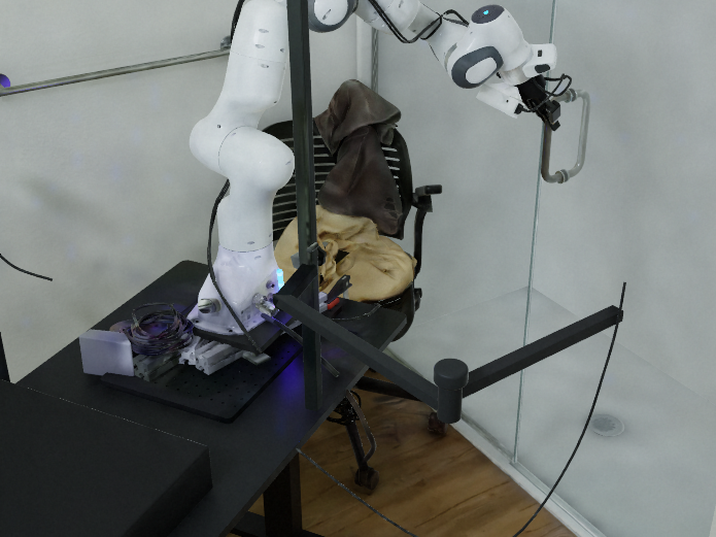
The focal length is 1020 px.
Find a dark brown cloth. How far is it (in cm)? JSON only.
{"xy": [370, 176], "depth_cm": 285.3}
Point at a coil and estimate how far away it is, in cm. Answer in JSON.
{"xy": [169, 314], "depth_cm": 207.8}
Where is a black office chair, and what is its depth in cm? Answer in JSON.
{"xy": [424, 206], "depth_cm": 287.8}
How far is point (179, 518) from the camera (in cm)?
164.7
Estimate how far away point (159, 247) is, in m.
2.87
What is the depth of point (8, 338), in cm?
271.3
